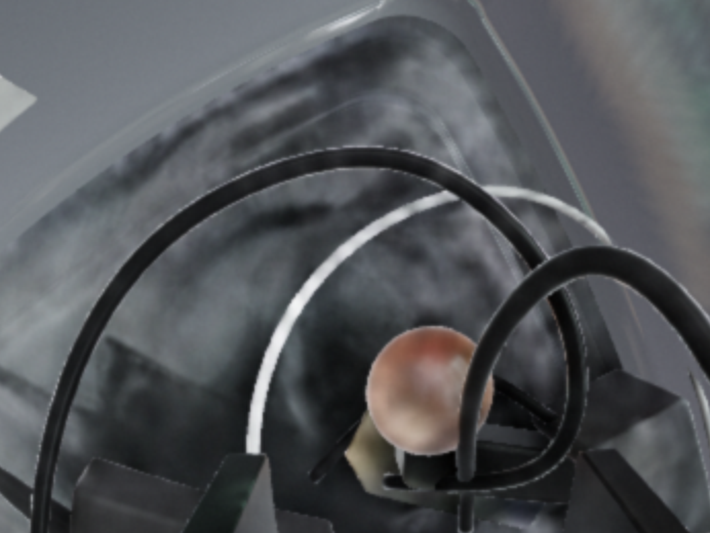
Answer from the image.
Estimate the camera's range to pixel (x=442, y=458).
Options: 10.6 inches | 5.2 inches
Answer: 5.2 inches
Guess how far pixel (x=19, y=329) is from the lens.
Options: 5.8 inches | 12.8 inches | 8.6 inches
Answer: 5.8 inches
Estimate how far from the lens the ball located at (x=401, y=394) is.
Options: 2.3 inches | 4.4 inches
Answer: 4.4 inches
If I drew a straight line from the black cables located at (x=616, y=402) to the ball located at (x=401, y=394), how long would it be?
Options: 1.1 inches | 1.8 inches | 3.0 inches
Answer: 3.0 inches
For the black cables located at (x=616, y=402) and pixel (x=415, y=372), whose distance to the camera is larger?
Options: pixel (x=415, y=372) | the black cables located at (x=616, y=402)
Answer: the black cables located at (x=616, y=402)
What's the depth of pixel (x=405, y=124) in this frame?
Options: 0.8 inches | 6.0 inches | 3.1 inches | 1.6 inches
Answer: 6.0 inches
